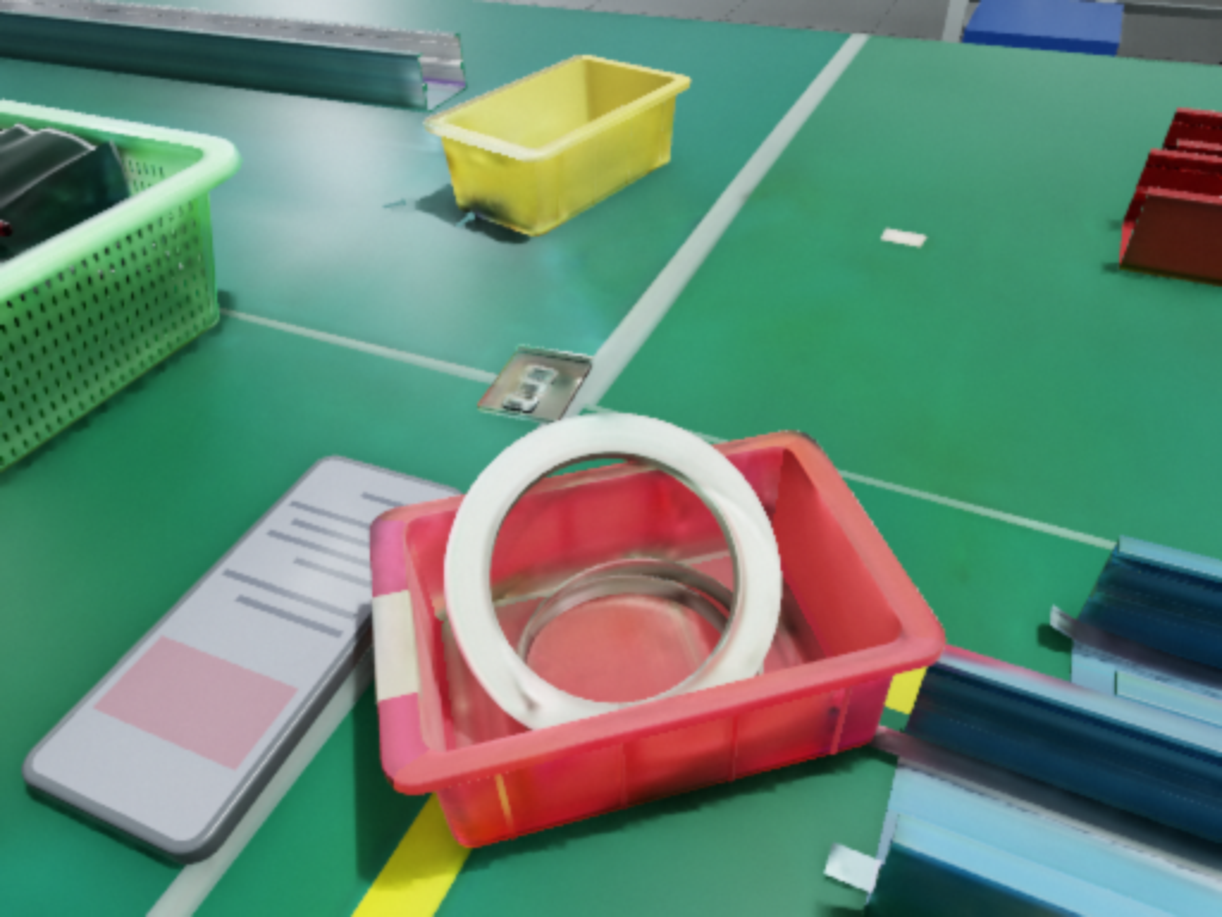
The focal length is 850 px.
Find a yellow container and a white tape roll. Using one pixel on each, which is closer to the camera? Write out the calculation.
Yellow container: at (507, 149), depth ≈ 47.9 cm
White tape roll: at (502, 488), depth ≈ 26.7 cm
Compare the depths: 26.7 < 47.9
Closer: white tape roll
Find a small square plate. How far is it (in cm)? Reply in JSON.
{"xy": [533, 383], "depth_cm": 39.9}
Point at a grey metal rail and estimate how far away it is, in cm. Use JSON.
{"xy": [232, 39], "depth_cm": 71.1}
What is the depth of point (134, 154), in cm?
43.1
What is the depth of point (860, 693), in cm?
23.8
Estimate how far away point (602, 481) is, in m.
0.279
